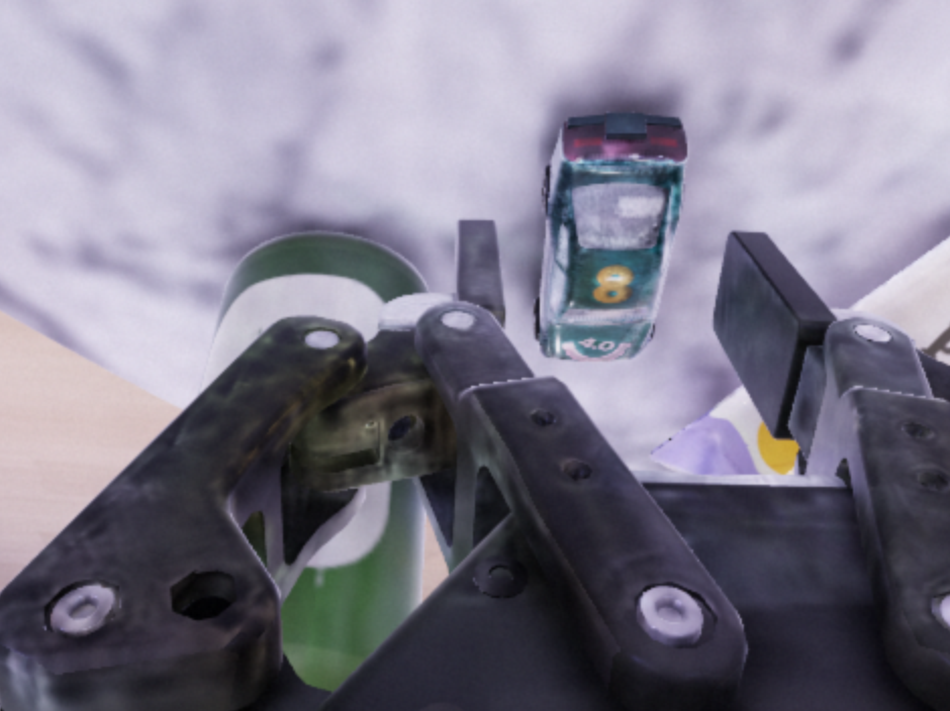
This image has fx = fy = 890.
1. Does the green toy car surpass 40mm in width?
No
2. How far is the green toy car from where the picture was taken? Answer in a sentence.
Relative to the camera, the green toy car sits at a depth of 167mm.
